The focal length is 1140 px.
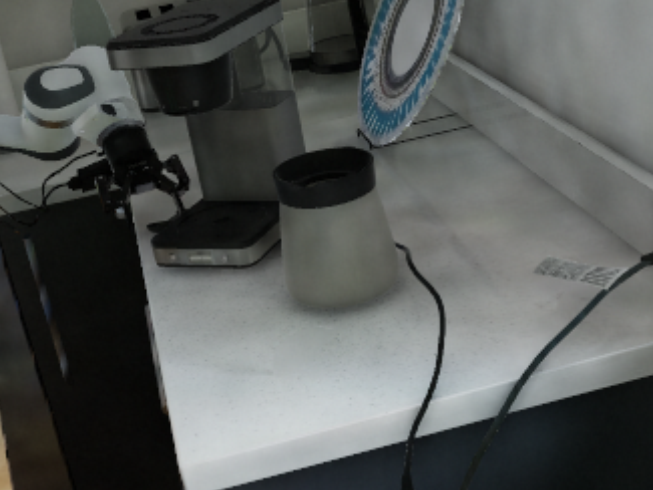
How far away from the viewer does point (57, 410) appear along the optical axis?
2380 millimetres

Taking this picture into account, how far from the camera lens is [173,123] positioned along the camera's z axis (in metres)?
2.456

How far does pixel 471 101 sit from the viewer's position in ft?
6.771

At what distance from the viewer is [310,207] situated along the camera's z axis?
143.1cm

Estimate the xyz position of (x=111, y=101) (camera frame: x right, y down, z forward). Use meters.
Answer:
(-0.354, -0.236, 1.882)

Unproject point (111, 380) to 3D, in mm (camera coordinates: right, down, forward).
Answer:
(-450, 284, 2383)

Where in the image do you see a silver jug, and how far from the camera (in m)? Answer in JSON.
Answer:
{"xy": [332, 195], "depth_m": 1.421}

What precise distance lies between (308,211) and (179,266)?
330 millimetres

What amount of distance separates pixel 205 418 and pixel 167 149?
1.093 metres

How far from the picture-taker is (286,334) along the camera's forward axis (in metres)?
1.435

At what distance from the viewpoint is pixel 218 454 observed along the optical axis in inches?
47.27

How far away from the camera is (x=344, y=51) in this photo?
259.4 centimetres

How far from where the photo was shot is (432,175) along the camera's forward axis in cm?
188.1
